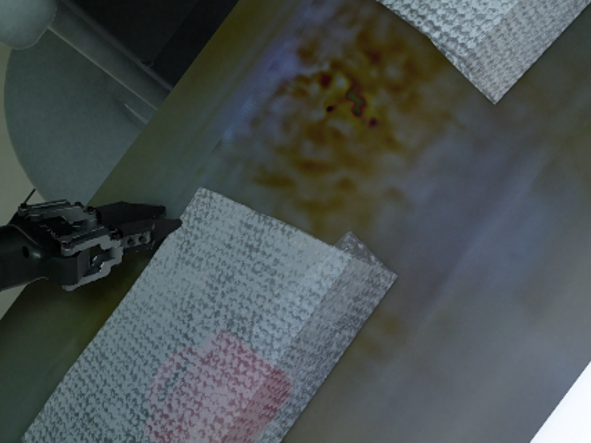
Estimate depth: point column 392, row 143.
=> 1.28 m.
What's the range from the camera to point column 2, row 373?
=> 1.34 m.
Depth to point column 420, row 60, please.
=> 1.29 m.
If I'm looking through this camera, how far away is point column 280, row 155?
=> 1.31 m.
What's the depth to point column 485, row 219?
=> 1.24 m.
